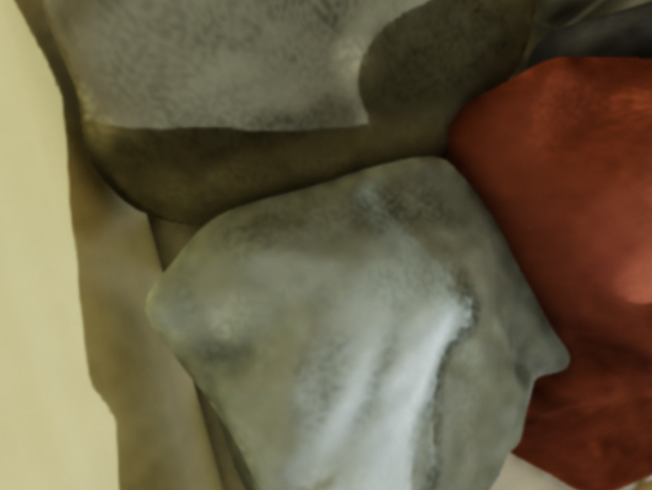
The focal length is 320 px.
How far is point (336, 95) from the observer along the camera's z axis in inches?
7.13

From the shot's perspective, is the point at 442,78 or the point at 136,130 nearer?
the point at 136,130

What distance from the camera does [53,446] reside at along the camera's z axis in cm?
10.9

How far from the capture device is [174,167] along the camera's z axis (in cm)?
17.0

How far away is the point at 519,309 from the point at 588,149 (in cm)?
10.7

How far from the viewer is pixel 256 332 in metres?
0.14

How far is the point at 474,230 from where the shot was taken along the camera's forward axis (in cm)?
18.2

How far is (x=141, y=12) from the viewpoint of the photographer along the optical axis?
0.14m

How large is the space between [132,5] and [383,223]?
0.451 ft

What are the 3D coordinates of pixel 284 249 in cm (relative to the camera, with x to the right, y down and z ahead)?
(-1.6, 0.2, 13.7)

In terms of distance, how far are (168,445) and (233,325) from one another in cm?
8.5

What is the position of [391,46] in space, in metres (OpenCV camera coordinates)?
(0.037, -0.108, 0.170)

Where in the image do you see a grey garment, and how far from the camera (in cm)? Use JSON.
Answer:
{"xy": [347, 325], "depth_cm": 12.8}

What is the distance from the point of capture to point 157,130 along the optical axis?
0.524 ft

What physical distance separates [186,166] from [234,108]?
0.125 feet

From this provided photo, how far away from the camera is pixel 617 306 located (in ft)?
0.51

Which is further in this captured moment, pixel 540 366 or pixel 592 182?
pixel 540 366

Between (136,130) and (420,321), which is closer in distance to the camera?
(420,321)
